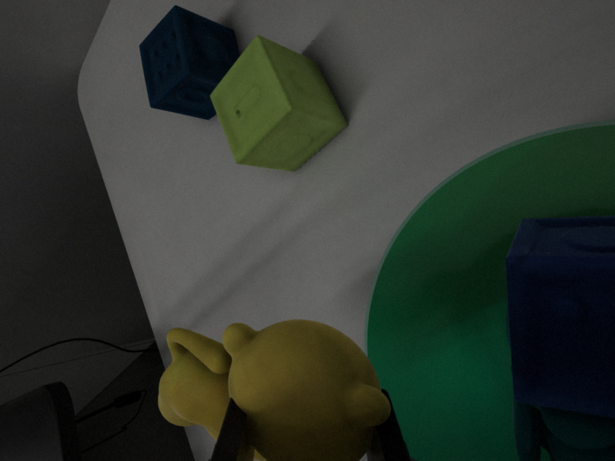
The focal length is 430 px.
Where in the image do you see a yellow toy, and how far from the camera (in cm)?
(305, 395), 10.8 cm

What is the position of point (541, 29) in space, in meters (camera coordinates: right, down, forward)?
(0.109, -0.094, 0.199)

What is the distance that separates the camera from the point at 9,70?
0.50 m

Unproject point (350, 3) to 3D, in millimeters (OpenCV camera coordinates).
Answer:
(27, -144, 268)

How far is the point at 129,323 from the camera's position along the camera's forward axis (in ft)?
4.64

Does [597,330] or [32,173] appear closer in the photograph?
[597,330]

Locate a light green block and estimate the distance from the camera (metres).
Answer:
(259, 98), 0.247 metres

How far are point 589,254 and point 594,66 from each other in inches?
4.15

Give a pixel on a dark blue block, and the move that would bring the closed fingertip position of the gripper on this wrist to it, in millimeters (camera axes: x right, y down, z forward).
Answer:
[177,68], offset (-93, -173, 172)

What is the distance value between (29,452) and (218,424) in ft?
1.12

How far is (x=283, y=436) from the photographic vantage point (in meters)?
0.11

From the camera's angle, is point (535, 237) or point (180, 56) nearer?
point (535, 237)

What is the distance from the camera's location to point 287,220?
30.7cm

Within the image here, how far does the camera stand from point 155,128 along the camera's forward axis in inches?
16.66

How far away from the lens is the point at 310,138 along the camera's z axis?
10.52 inches

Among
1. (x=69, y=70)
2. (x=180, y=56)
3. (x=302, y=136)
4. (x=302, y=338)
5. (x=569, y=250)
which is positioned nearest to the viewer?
(x=302, y=338)

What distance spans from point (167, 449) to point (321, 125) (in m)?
1.94

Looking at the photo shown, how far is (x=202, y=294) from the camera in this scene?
0.38m

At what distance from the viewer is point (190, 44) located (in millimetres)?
302

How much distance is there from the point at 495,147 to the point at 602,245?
90mm
